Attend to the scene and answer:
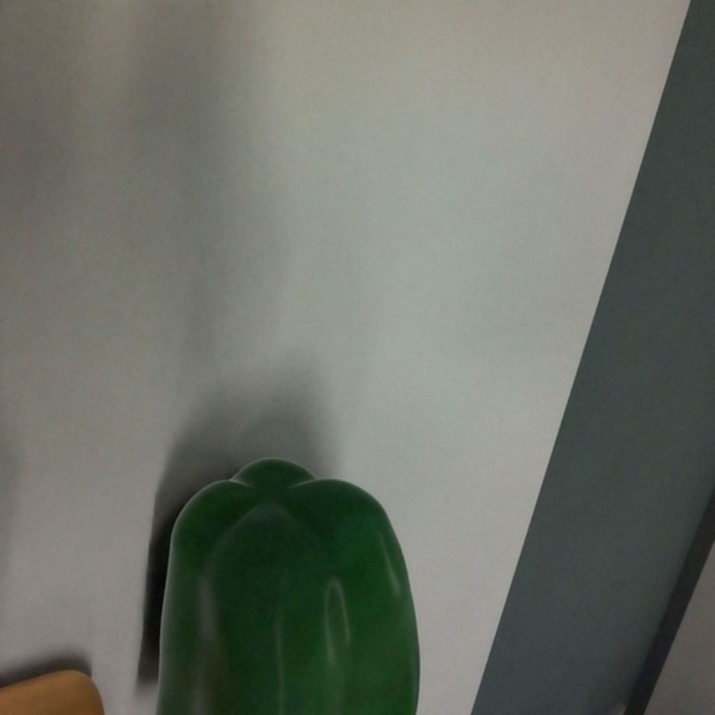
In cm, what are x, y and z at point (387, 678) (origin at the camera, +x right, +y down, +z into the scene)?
(0.8, 8.6, 23.1)

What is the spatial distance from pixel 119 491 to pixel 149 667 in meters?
0.067

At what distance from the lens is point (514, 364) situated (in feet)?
1.115

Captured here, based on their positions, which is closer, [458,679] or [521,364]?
[521,364]

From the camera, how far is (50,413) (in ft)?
0.621

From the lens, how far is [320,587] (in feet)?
0.647

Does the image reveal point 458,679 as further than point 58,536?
Yes

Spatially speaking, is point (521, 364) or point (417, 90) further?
point (521, 364)

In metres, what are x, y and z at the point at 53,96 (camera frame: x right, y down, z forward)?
(-0.057, -0.049, 0.162)

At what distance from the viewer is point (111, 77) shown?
0.554 ft

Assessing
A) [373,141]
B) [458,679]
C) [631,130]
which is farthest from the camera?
[458,679]

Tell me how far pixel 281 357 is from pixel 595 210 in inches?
6.41

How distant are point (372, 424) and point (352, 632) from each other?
0.284ft

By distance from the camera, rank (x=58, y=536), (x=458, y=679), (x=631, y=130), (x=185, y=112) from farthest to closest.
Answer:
(x=458, y=679)
(x=631, y=130)
(x=58, y=536)
(x=185, y=112)

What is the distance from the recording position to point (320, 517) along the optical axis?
0.676 feet

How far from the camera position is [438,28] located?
23.2 centimetres

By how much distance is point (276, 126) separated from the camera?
0.204 meters

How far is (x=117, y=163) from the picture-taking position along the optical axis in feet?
0.582

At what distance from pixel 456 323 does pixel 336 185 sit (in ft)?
0.286

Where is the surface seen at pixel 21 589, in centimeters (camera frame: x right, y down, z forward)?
(-7.9, 5.5, 20.3)

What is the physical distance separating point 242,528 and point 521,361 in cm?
17.3

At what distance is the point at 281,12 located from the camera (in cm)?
19.2
